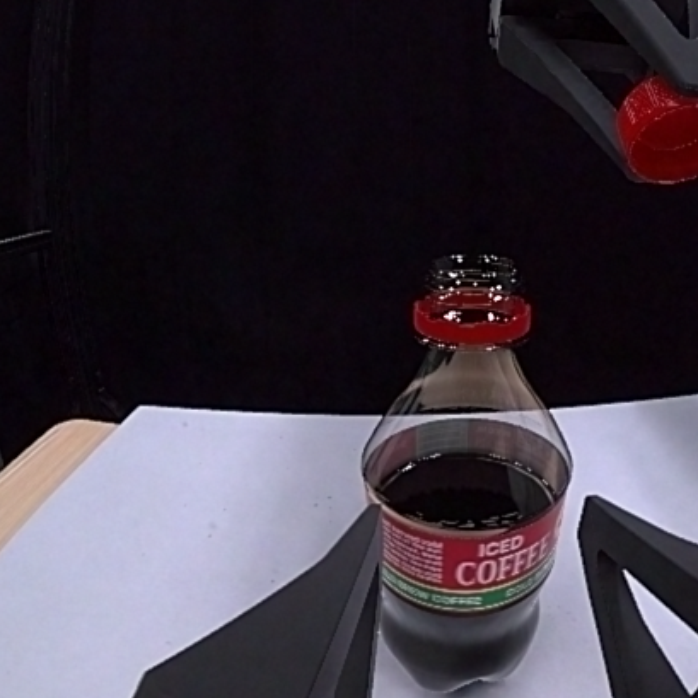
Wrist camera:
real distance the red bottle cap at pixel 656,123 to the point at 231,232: 1094 millimeters
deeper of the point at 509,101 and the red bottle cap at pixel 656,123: The point at 509,101
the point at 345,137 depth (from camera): 952 millimeters
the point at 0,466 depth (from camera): 1375 millimeters
